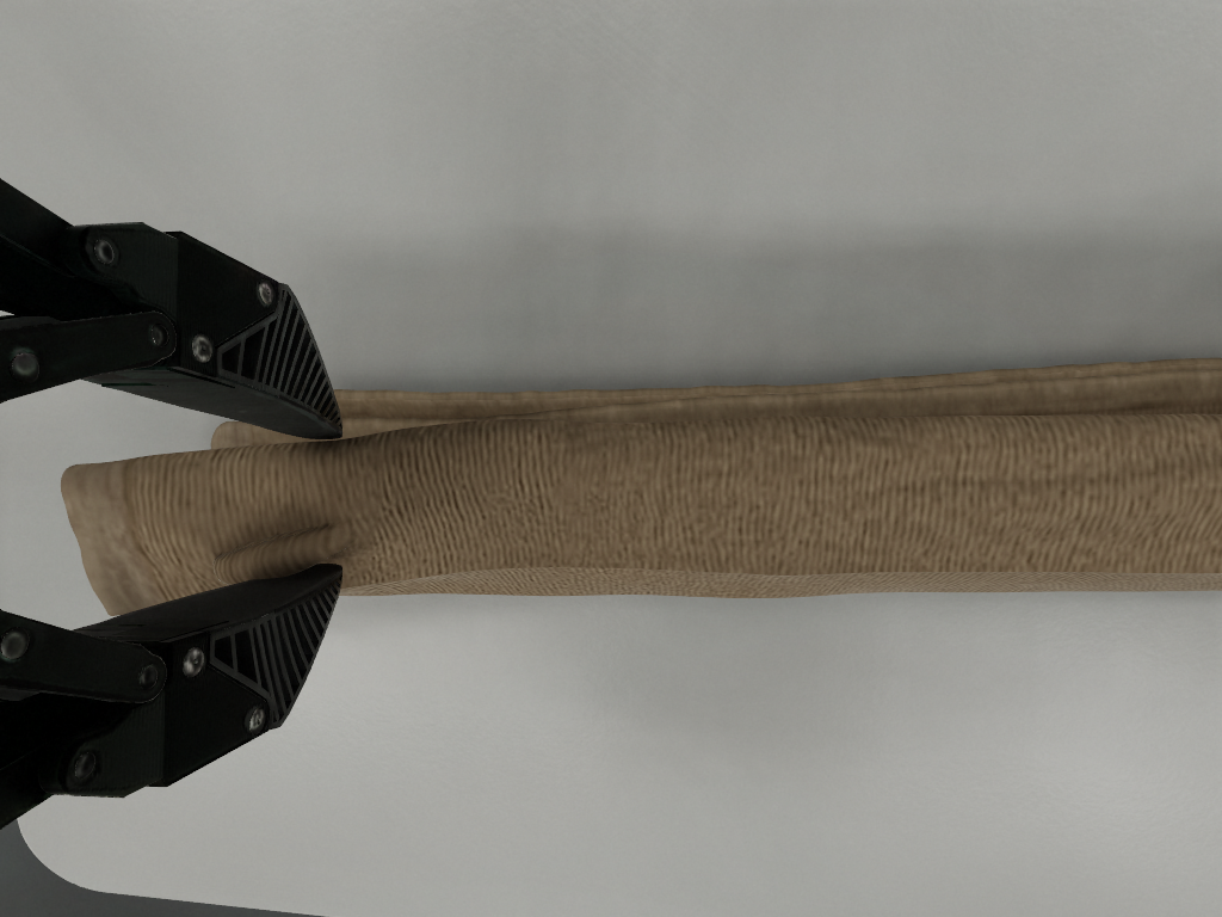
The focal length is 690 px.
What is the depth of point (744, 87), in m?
0.22
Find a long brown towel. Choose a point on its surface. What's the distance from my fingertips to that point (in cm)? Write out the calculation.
Where the fingertips would meet: pixel (326, 501), depth ≈ 19.8 cm
Long brown towel: pixel (576, 522), depth ≈ 19.7 cm
Forward = object depth − fingertip depth = 19.7 − 19.8 = -0.1 cm
Right of the fingertips ≈ 7.2 cm
Down from the fingertips ≈ 0.6 cm
Straight-line distance = √(forward² + right² + down²) = √((-0.1)² + 7.2² + 0.6²) = 7.2 cm
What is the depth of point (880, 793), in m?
0.30
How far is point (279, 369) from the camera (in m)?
0.15
